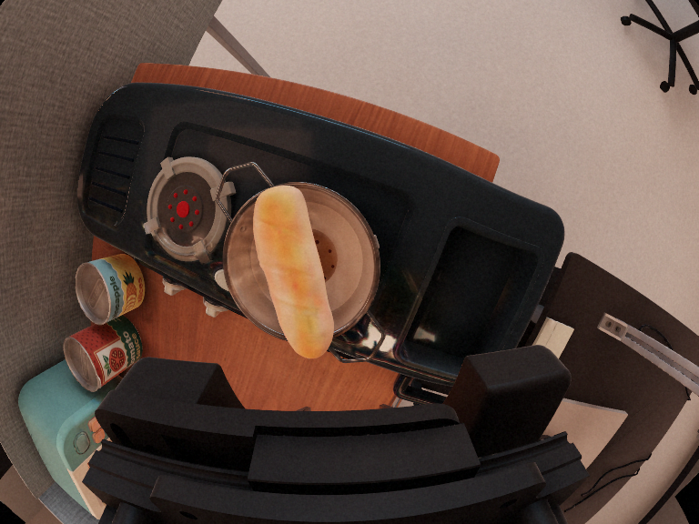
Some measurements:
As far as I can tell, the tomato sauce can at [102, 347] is 9.0 in from the camera.
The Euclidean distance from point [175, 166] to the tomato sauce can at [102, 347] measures 8.2 in.
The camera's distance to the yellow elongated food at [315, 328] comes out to 6.2 in.
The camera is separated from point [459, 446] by 1.3 in.
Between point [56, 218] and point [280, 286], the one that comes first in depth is point [280, 286].
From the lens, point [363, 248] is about 7.2 in away.
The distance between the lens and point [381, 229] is 7.9 in.
